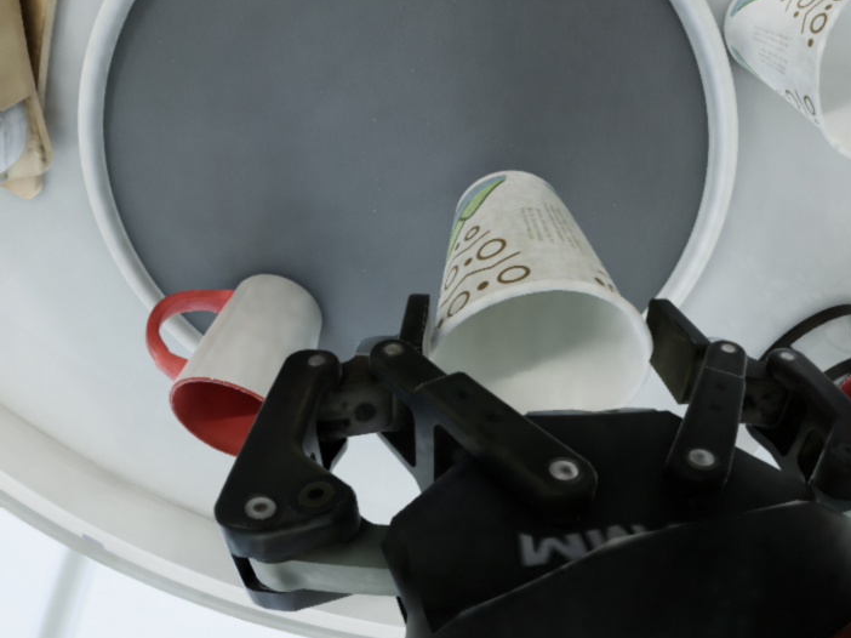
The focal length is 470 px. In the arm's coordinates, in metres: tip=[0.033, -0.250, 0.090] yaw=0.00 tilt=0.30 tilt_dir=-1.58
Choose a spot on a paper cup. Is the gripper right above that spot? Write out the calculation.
Paper cup: pixel (814, 57)
Going straight down, the gripper lands at: (514, 200)
Gap right in the image ≈ 0.124 m
Gap up in the image ≈ 0.103 m
Image right, in the arm's axes = (cos(yaw), sin(yaw)) = (cos(0.00), sin(0.00)) = (1.000, 0.000)
Image up, in the arm's axes = (-sin(yaw), cos(yaw)) = (0.000, 1.000)
Move = gap right × image right + gap up × image up = 0.124 × (1.000, 0.000) + 0.103 × (0.000, 1.000) = (0.124, 0.103) m
New position = tip + move = (0.033, -0.250) + (0.124, 0.103) = (0.157, -0.147) m
Distance to move = √(0.124² + 0.103²) = 0.161 m
Lined up (within 0.02 m)? 0.161 ≥ 0.02, so no
